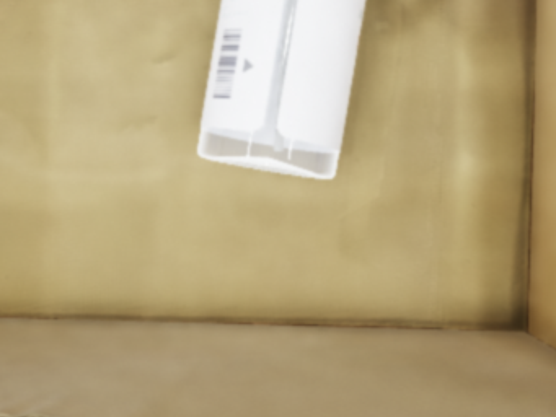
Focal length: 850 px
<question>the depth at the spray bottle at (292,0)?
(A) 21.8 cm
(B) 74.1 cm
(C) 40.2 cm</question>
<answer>(A) 21.8 cm</answer>
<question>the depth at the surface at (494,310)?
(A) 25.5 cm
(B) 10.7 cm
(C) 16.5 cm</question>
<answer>(A) 25.5 cm</answer>
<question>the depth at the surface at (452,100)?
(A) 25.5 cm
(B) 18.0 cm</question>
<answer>(A) 25.5 cm</answer>
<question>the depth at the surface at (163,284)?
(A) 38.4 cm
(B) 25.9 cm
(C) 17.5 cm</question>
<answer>(B) 25.9 cm</answer>
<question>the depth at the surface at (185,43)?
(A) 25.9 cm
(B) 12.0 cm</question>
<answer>(A) 25.9 cm</answer>
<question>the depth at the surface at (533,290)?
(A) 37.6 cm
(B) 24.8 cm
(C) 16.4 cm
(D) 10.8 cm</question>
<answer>(B) 24.8 cm</answer>
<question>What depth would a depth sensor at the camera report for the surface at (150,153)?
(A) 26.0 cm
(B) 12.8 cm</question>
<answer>(A) 26.0 cm</answer>
